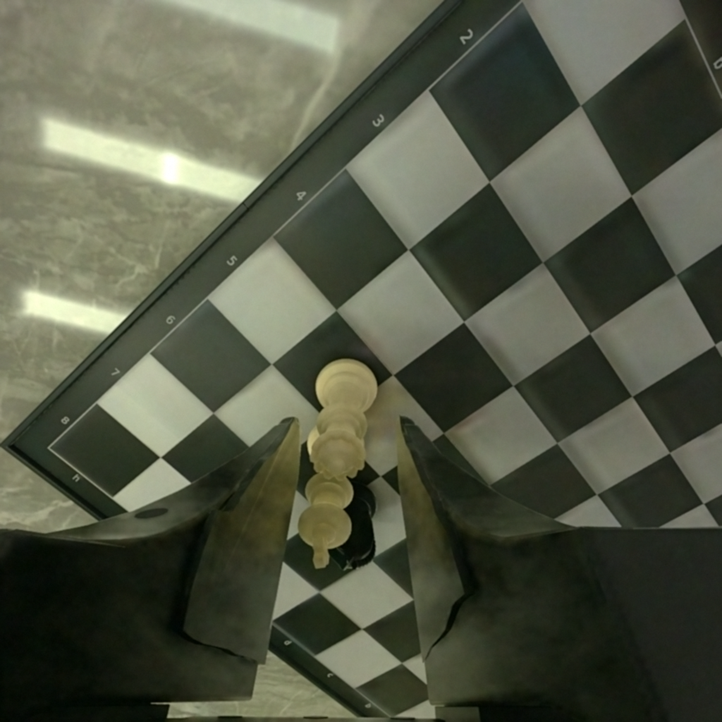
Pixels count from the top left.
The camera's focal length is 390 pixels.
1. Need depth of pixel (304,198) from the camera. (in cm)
The depth is 13.9 cm.
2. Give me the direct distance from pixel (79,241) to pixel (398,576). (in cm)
21.6 cm
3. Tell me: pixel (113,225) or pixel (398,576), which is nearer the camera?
That would be pixel (113,225).
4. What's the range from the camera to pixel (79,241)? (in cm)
Depth: 16.7 cm.
